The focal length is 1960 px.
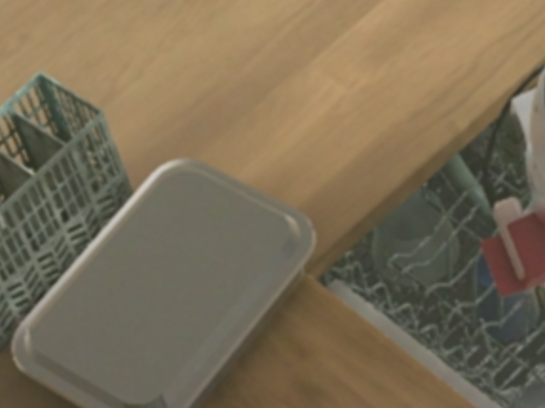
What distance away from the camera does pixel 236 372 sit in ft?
4.885

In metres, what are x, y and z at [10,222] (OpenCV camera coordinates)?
(-0.198, 0.014, 1.483)

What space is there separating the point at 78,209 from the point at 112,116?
157mm

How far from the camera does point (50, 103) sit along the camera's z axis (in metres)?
1.549

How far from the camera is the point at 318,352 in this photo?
1.488 metres

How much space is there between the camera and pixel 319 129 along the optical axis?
1614 mm

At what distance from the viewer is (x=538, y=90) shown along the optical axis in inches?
51.44

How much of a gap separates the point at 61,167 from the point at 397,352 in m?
0.289

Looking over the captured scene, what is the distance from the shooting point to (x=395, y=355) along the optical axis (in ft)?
4.837

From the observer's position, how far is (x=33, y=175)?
1.462 m

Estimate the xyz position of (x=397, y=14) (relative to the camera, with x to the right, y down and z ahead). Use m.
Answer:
(0.107, -0.162, 1.674)

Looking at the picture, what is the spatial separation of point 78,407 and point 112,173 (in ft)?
0.637

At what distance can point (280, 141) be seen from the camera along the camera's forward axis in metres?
1.613

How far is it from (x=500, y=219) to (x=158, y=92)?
35.8cm

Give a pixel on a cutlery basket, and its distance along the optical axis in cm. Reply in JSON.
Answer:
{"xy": [29, 205], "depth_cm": 154.2}
